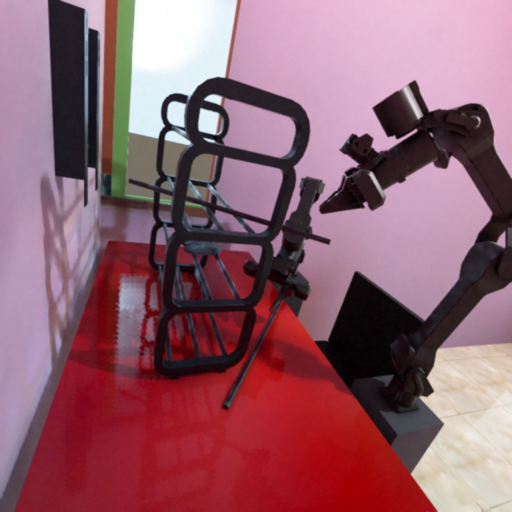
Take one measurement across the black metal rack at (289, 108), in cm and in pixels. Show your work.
Physical size ≈ 51.9 cm
Edges: (213, 371), (239, 82)
Size in the image = sqrt((239 - 213)^2 + (371 - 82)^2) = 290 px
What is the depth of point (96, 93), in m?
0.56
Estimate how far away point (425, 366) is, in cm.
57.6
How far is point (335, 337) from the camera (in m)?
1.26
